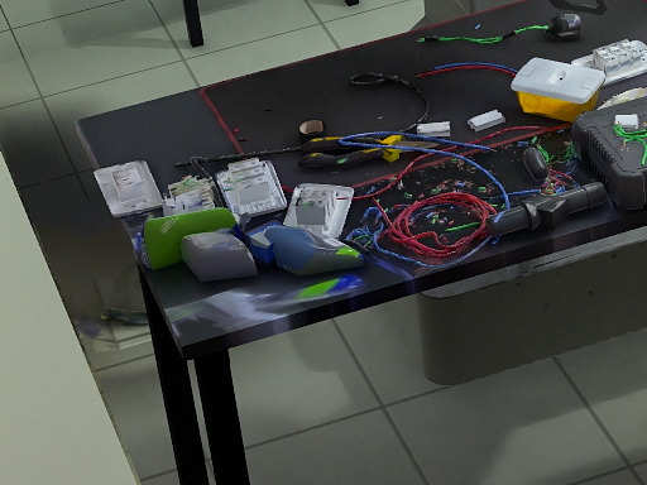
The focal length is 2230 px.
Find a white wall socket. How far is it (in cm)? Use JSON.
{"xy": [560, 90], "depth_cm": 311.8}
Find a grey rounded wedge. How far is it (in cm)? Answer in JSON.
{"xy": [204, 255], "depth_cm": 292.1}
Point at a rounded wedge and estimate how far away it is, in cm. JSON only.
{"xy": [329, 255], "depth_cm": 291.6}
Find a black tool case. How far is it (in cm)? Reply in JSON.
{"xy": [609, 159], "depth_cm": 296.7}
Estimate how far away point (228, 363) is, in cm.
288.7
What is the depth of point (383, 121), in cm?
319.8
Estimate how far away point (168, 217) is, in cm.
294.7
